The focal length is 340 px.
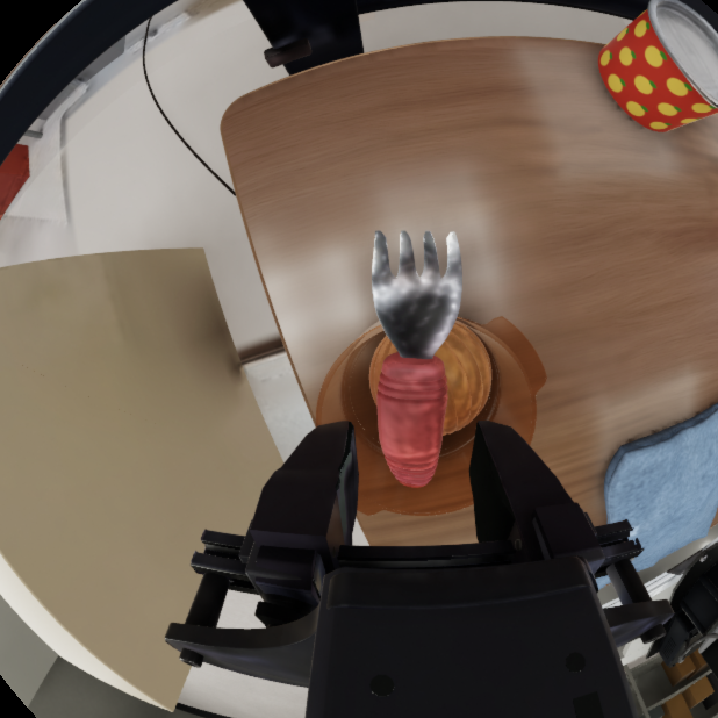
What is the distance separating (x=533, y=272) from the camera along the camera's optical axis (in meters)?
0.138

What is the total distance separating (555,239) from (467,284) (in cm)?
5.0

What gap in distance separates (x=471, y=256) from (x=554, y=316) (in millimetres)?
51

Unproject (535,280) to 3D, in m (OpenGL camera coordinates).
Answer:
(0.081, 0.038, -0.139)

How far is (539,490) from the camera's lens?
0.206ft

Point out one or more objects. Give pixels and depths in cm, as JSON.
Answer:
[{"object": "blue napkin", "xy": [679, 498], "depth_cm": 14.0}, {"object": "fork", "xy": [403, 429], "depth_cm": 12.2}]

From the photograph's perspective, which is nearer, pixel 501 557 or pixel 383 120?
pixel 501 557

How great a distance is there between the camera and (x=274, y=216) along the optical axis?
5.68 inches

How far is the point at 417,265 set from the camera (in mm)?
144

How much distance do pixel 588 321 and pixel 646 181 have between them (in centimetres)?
9.0

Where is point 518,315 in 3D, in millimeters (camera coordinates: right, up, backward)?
(74, 21, -144)

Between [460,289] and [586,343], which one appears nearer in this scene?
[460,289]

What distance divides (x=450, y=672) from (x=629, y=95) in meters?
0.217

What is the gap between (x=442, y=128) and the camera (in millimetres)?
126

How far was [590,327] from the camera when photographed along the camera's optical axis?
0.462 ft

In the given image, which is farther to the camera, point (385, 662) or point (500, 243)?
point (500, 243)

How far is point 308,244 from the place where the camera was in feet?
0.480

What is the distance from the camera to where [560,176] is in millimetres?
124
